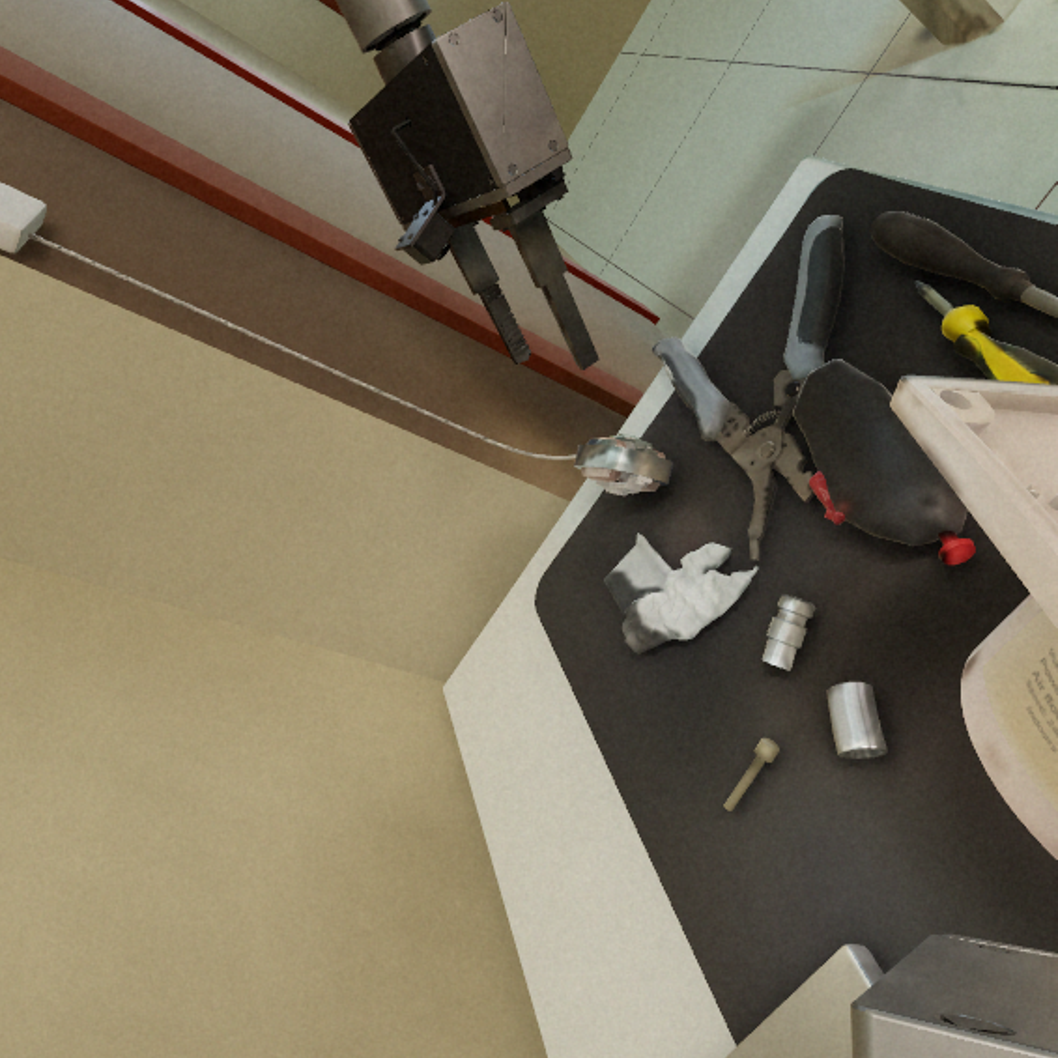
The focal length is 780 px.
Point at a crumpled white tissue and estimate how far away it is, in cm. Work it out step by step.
Pixel: (645, 625)
Endpoints: (629, 646), (701, 548)
Size in pixels = sqrt((701 - 629)**2 + (646 - 548)**2) = 122 px
True size ~ 7.2 cm
Distance from the camera = focal length * true size / size in pixels = 780 * 7.2 / 122 = 46.0 cm
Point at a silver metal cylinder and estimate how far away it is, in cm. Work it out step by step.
Pixel: (858, 701)
Endpoints: (846, 682), (864, 758)
Size in pixels = sqrt((864 - 846)**2 + (758 - 682)**2) = 78 px
True size ~ 3.3 cm
Distance from the camera = focal length * true size / size in pixels = 780 * 3.3 / 78 = 33.0 cm
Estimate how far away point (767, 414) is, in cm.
44.0
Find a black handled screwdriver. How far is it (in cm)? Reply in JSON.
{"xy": [924, 242], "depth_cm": 37.5}
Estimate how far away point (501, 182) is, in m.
0.38
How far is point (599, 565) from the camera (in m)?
0.54
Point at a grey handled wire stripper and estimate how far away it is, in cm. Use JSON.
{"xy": [821, 283], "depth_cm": 43.1}
